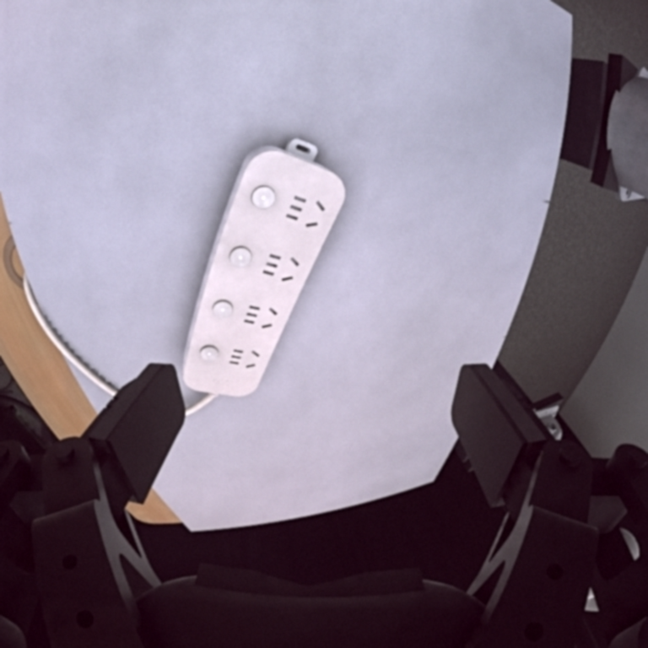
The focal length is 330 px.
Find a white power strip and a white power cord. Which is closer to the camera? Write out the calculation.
White power strip: at (267, 234), depth ≈ 20.2 cm
White power cord: at (88, 372), depth ≈ 25.5 cm
Depths: 20.2 < 25.5
Answer: white power strip
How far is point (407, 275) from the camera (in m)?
0.290
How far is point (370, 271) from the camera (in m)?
0.278
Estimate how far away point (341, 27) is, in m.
0.154
